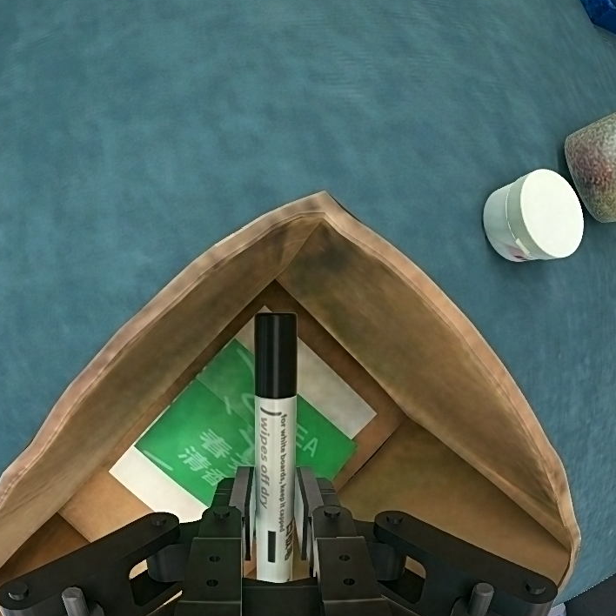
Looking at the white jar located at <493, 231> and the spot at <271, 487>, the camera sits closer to the spot at <271, 487>.
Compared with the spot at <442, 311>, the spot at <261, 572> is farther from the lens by 6.1 cm.
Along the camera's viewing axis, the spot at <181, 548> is 9.2 cm out.
